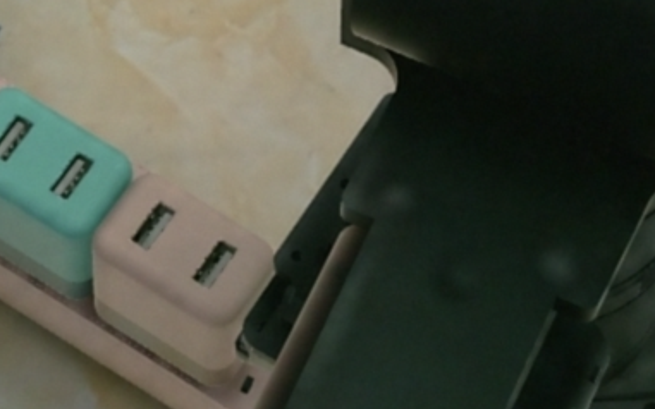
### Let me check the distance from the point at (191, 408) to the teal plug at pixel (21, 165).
They're about 0.086 m apart.

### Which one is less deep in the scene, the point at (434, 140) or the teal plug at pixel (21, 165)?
The point at (434, 140) is nearer the lens.

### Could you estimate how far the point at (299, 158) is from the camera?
Roughly 0.970 m from the viewpoint.

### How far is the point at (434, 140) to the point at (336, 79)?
The distance is about 0.331 m.

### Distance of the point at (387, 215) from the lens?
0.644 m.

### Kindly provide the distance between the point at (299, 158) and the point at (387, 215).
Approximately 0.327 m.

